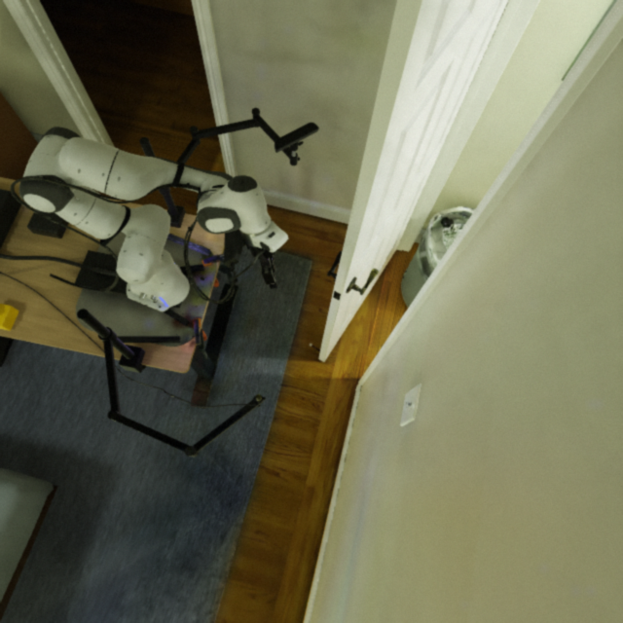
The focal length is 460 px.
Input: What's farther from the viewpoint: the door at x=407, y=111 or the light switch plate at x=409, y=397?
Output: The light switch plate is further.
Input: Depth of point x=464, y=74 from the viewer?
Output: Approximately 1.33 meters.
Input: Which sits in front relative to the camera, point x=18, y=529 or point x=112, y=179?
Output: Point x=112, y=179.
